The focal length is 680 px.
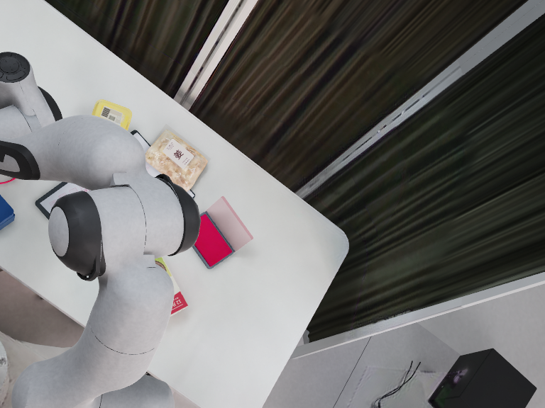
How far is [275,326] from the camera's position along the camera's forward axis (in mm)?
1655

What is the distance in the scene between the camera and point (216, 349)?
1577 mm

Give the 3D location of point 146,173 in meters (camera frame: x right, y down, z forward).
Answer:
(-0.184, -0.044, 0.996)

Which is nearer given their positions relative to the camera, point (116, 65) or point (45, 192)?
point (45, 192)

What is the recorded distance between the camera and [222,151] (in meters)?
1.762

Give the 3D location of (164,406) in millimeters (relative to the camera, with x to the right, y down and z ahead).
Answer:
(-173, 326, 1095)

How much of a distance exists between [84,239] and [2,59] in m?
0.478

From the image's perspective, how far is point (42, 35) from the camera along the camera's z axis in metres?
1.674

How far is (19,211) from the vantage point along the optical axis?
1507mm

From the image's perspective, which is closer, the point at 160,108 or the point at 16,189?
the point at 16,189

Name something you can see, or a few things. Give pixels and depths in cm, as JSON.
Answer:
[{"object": "blue block", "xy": [0, 213], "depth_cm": 143.4}]

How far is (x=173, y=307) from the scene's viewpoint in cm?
152.1

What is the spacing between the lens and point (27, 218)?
59.38 inches

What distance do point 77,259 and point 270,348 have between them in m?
0.824

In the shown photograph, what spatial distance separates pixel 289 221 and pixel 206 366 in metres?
0.436

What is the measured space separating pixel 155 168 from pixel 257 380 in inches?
22.11

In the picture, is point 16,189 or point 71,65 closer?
point 16,189

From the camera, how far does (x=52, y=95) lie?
64.19 inches
